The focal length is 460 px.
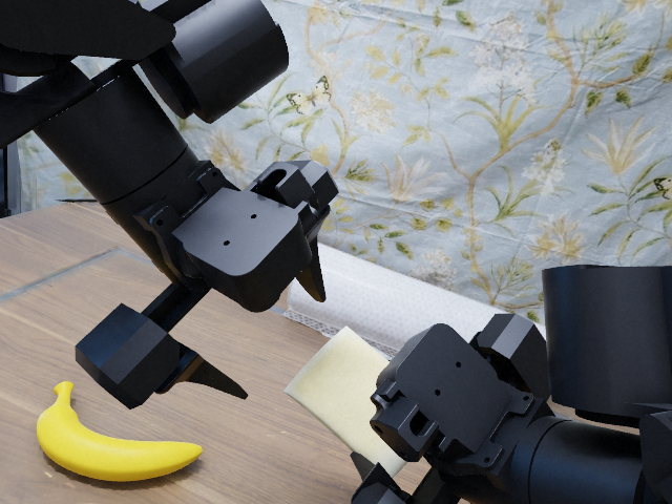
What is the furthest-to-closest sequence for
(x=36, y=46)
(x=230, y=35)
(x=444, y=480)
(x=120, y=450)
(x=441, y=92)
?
(x=441, y=92), (x=120, y=450), (x=444, y=480), (x=230, y=35), (x=36, y=46)

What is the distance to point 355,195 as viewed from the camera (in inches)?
36.23

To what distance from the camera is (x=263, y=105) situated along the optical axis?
0.88 m

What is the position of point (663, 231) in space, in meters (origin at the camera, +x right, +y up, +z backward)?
(0.601, 0.038, -0.839)

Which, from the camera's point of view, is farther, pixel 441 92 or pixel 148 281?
pixel 441 92

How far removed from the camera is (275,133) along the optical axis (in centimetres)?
89.3

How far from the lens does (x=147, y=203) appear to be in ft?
0.76

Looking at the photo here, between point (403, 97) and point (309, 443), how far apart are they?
2.034ft

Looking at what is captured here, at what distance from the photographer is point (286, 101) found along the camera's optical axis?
2.880ft

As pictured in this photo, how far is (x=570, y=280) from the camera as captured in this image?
0.20 meters

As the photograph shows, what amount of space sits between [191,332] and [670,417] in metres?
0.61

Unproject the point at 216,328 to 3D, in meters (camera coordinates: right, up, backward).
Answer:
(-0.182, -0.116, -0.697)

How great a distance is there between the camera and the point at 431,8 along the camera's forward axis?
80.2 cm

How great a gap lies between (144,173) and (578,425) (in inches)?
9.54

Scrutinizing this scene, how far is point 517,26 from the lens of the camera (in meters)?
0.78

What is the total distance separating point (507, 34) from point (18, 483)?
0.91 meters

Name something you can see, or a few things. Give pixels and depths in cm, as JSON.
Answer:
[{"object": "yellow toy banana", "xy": [74, 443], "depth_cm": 42.5}]

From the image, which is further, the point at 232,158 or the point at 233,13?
the point at 232,158
